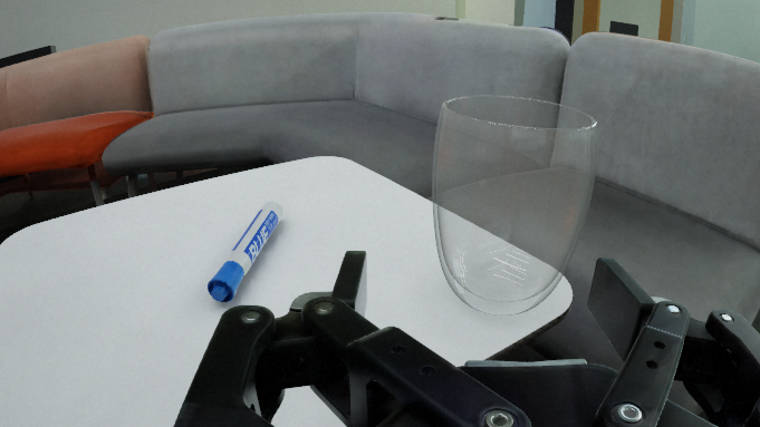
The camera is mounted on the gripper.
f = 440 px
If the gripper moves 5cm in the direction it points, is it still short of the clear cup, or not? -> No
Determine the axial distance between the fingertips and the marker seen at (x=270, y=216). -> The fingertips would draw even with the marker seen at (x=270, y=216) after a forward move of 15.4cm.
How far ahead of your fingertips is pixel (x=223, y=236), counting only the way the gripper faces? -> Moving straight along its axis, the tool tip reaches the level of pixel (x=223, y=236) after 15.0cm.
Please estimate the fingertips' distance from pixel (x=284, y=191). -> Distance from the claw tips to pixel (x=284, y=191) is estimated at 28.9cm.
